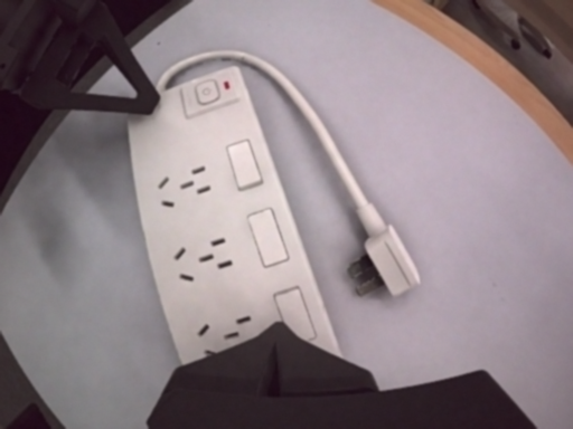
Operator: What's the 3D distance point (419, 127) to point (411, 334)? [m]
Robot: 0.147
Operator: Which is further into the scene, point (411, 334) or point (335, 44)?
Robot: point (335, 44)
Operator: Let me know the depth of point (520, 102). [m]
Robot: 0.220
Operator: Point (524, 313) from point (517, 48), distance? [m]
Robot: 1.655
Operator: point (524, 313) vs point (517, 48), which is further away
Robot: point (517, 48)
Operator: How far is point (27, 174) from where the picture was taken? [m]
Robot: 0.187
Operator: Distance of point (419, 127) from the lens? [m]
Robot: 0.188
